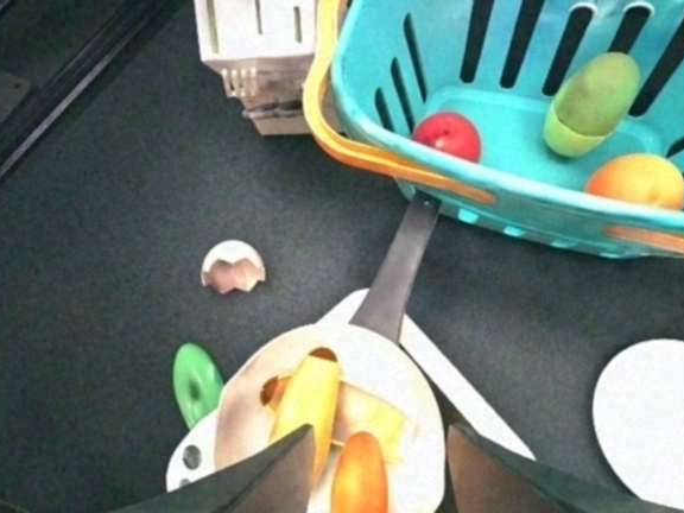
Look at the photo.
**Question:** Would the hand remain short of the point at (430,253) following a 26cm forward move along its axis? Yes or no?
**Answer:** no

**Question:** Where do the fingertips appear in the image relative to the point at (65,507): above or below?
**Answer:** above

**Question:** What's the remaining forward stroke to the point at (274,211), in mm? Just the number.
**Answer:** 214

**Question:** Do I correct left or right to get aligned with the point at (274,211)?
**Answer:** left

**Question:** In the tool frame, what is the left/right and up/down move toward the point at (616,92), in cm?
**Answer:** right by 14.8, up by 7.6

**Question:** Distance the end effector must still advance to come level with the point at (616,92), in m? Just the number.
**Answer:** 0.182

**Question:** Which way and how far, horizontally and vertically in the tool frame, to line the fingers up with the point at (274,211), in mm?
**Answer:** left by 79, down by 16

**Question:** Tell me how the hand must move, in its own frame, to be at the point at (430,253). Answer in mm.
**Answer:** right by 41, down by 34, forward by 177

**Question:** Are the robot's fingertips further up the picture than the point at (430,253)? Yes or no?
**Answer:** no

